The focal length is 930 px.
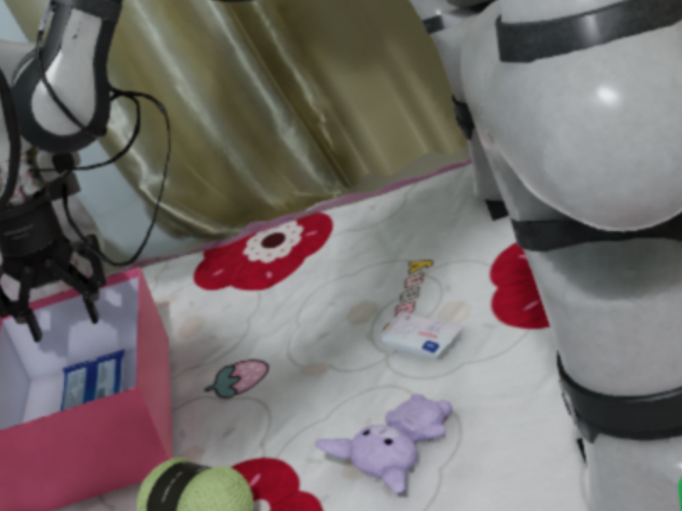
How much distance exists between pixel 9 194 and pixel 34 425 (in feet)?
1.862

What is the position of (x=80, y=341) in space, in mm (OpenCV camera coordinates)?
(-346, 114, 1216)

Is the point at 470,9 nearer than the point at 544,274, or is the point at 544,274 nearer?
the point at 544,274

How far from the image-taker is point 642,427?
628 millimetres

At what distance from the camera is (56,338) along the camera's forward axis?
1208 mm

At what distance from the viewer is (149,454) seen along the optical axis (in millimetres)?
975

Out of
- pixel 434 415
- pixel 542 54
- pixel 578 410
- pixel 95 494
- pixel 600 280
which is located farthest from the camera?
pixel 95 494

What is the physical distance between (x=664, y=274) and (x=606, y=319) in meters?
0.044

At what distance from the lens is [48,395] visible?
46.64 inches

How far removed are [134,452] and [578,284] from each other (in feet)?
1.815

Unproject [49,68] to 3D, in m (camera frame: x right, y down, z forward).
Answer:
(-0.286, -0.184, 0.889)

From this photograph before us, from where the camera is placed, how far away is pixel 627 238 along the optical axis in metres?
0.599

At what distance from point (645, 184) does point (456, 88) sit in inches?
28.88

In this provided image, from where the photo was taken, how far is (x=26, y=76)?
34.99 inches

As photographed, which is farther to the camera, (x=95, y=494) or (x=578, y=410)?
(x=95, y=494)

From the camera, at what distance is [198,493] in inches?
33.00

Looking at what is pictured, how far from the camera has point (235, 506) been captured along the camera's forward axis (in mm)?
839
